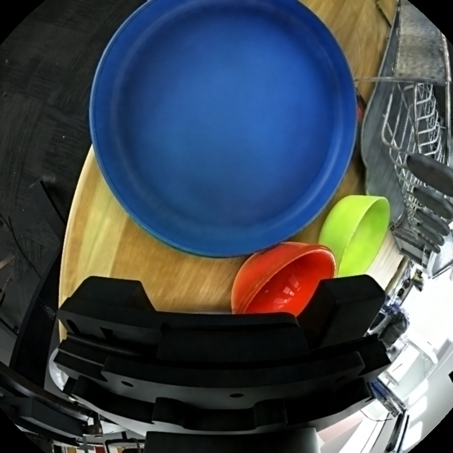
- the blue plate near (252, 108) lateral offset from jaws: right by 1.6cm
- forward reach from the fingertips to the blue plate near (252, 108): 2.3cm
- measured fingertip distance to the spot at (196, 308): 4.6cm
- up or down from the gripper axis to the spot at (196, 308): down
